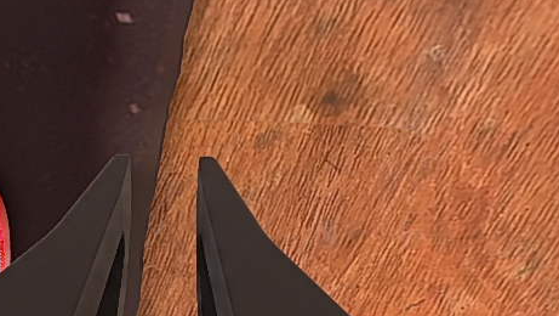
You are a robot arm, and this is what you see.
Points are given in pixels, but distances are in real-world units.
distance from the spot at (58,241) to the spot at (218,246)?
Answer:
My estimate is 2.2 centimeters.
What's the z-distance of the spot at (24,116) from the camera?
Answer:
Approximately 18.8 centimeters.
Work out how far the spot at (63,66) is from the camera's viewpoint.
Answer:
About 18.6 centimeters.
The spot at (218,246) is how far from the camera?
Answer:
The depth is 7.9 centimeters.
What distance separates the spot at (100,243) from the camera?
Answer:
7.6 centimeters.
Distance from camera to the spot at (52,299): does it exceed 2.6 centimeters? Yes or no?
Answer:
Yes.
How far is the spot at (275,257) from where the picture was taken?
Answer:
Maybe 7.8 centimeters.
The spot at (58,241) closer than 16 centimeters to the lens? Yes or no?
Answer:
Yes.
